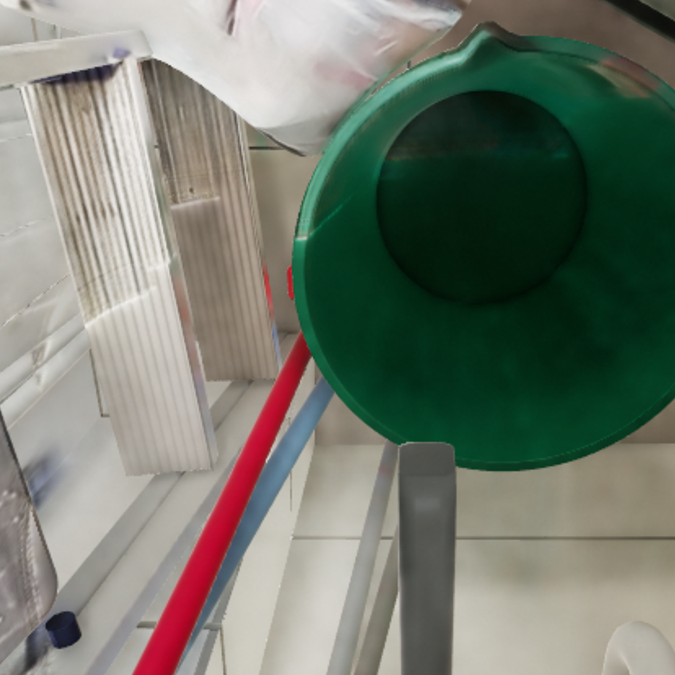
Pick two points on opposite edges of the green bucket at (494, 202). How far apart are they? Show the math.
True size ≈ 39.0 cm
Opposite edges: (365, 102), (668, 405)
Apparent size = sqrt((668 - 365)^2 + (405 - 102)^2) = 429 px
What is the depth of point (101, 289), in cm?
57.5
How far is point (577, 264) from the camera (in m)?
0.949
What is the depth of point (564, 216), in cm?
96.4
